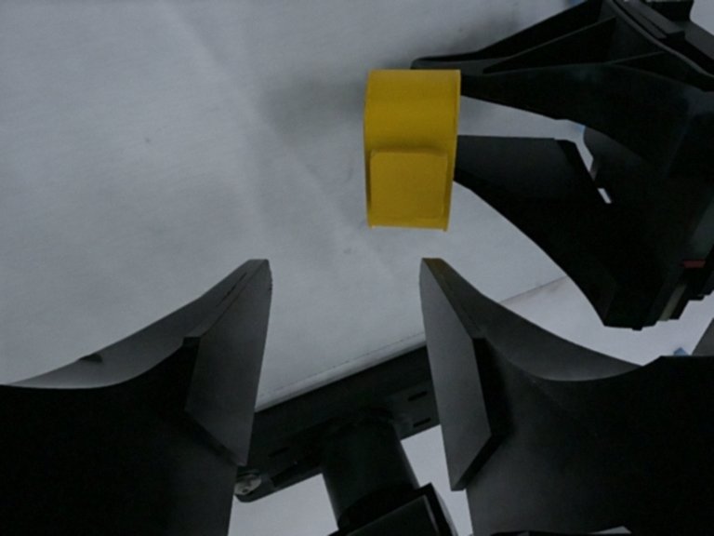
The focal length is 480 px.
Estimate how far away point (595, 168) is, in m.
0.226
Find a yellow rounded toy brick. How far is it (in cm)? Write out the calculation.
Pixel: (415, 142)
Opposite edges: (405, 227), (413, 69)
Span in pixels = sqrt((413 - 405)**2 + (227 - 69)**2) = 158 px
True span ~ 5.8 cm
Depth = focal length * true span / span in pixels = 480 * 5.8 / 158 = 17.6 cm
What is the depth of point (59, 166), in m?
0.207
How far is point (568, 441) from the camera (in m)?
0.056
